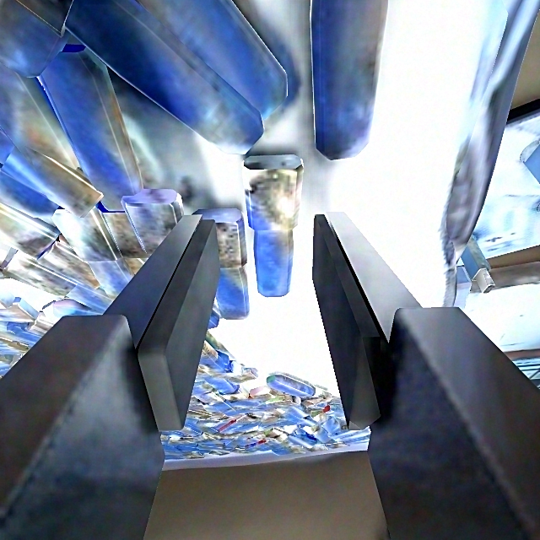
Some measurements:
The picture puts the spot at pixel 34,284 at a depth of 104 millimetres.
The picture puts the spot at pixel 499,103 at a depth of 76 millimetres.
The picture puts the spot at pixel 453,62 at a depth of 62 millimetres.
